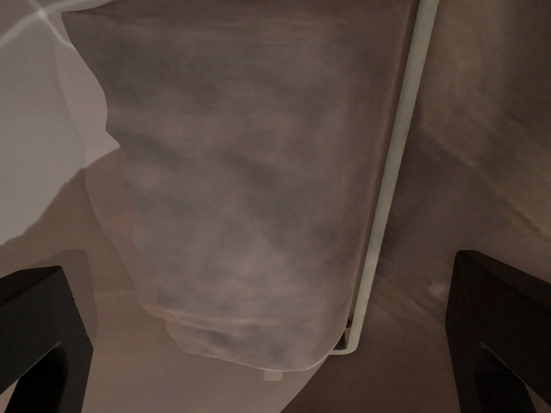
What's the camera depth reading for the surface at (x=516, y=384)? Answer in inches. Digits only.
3.3
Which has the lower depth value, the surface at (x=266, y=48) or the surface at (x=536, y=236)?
surface at (x=266, y=48)
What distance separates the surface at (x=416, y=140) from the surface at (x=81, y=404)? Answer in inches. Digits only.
2.4
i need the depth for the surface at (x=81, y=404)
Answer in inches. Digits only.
3.6
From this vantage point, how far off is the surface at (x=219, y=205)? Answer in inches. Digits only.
3.1
